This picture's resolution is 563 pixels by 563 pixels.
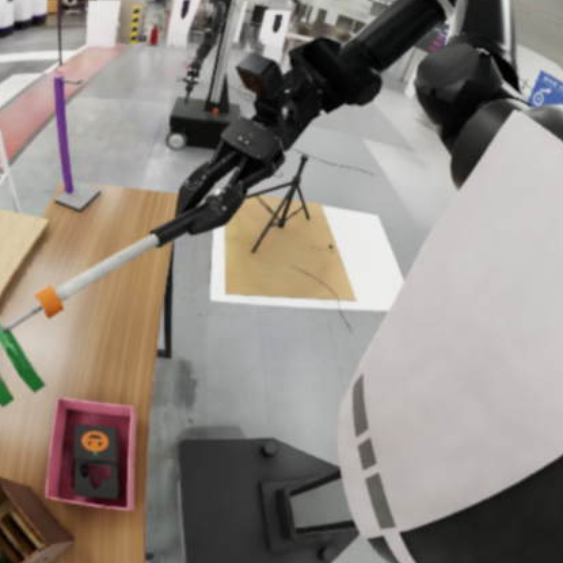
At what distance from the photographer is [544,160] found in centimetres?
12.4

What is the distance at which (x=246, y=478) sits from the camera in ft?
3.303

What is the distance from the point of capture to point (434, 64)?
23.9cm

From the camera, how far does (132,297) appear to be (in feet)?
2.045

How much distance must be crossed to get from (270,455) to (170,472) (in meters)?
0.459

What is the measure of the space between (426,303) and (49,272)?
698 mm

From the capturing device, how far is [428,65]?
243 mm

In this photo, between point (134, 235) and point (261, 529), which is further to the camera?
point (261, 529)

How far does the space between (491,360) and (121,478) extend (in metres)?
0.501

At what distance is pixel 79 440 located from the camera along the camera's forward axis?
0.394 m

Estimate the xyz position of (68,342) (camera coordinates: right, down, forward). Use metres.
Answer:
(-0.380, 0.115, 0.521)

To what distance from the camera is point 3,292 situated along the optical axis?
51.1 centimetres

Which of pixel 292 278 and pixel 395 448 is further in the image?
pixel 292 278

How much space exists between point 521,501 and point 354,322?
187.3 centimetres

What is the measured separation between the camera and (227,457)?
1.036m

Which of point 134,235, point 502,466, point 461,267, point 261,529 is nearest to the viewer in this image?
point 502,466

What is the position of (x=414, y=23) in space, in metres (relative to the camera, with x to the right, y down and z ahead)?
(0.205, -0.376, 0.375)
